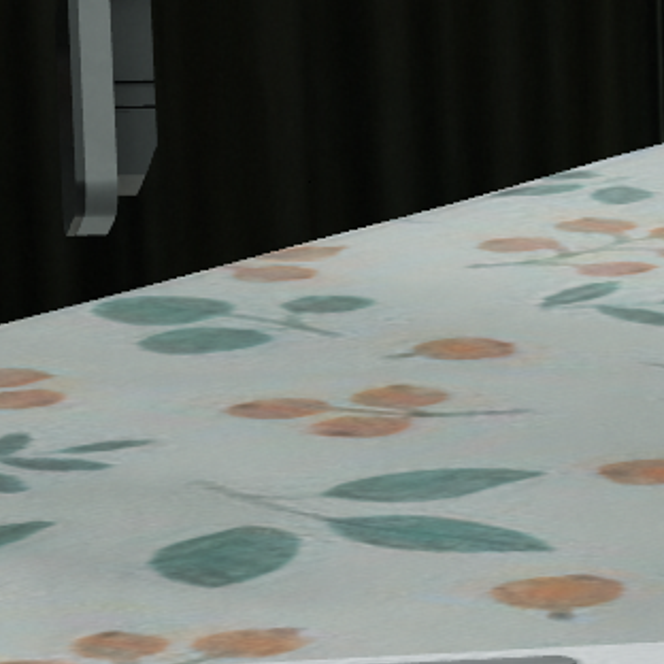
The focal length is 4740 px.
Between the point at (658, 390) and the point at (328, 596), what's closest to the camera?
the point at (328, 596)
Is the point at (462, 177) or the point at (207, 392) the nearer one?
the point at (207, 392)
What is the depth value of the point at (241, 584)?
34.8 in
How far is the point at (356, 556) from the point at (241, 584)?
1.1 in
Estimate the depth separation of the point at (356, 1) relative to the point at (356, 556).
32.6 in
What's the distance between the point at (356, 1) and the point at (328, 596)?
34.5 in
